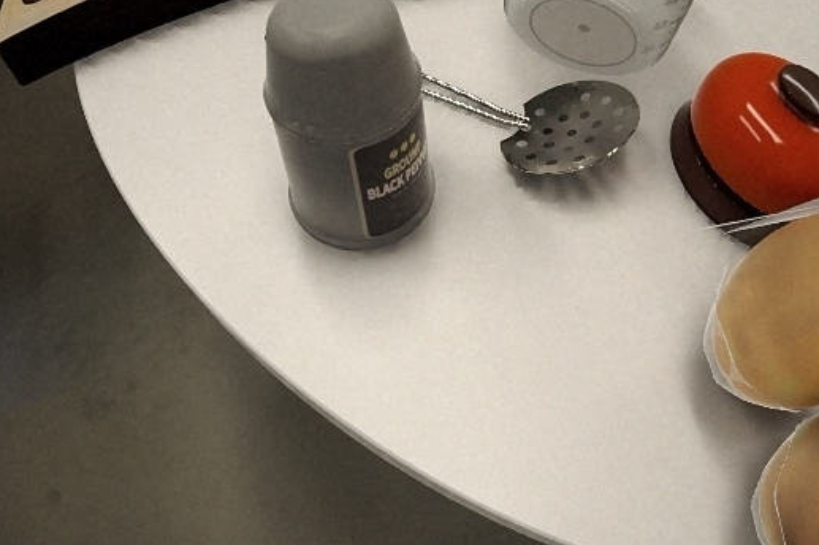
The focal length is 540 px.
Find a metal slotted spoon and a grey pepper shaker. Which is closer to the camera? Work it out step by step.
Metal slotted spoon: at (572, 91), depth ≈ 17.8 cm
Grey pepper shaker: at (350, 189), depth ≈ 13.3 cm
Comparison: 13.3 < 17.8
Answer: grey pepper shaker
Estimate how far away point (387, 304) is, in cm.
15.0
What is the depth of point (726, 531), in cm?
11.6
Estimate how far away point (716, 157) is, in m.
0.148
